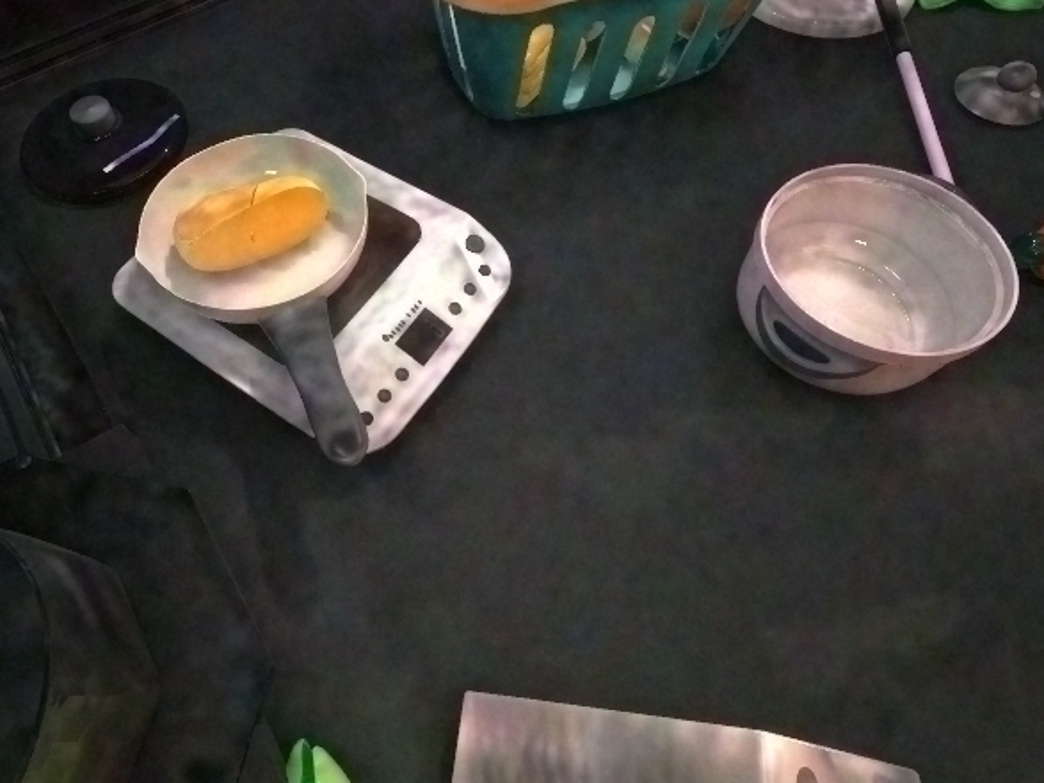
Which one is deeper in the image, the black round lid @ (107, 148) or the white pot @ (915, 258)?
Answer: the black round lid
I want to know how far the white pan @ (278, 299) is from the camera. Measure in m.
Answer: roughly 0.356 meters
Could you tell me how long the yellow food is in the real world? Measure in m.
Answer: roughly 0.080 meters
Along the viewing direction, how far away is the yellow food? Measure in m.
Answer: roughly 0.347 meters
